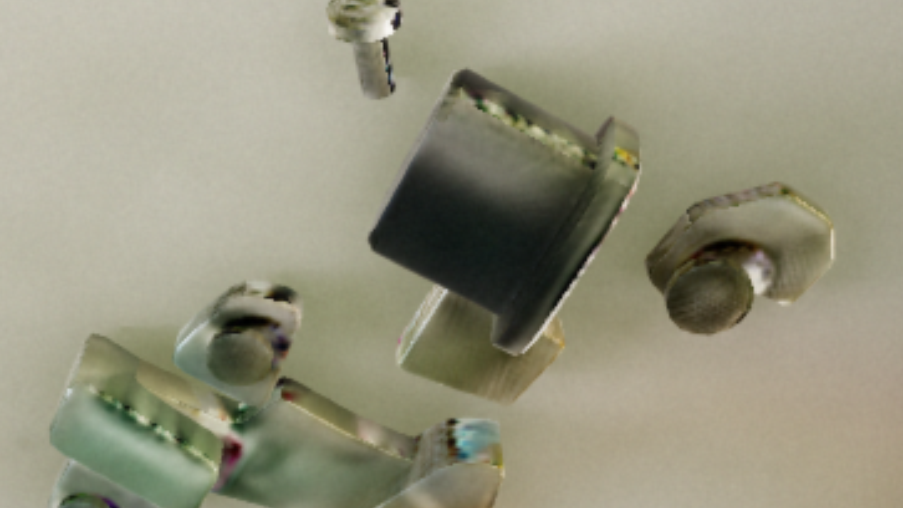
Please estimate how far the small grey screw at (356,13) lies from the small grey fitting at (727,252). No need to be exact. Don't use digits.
four centimetres
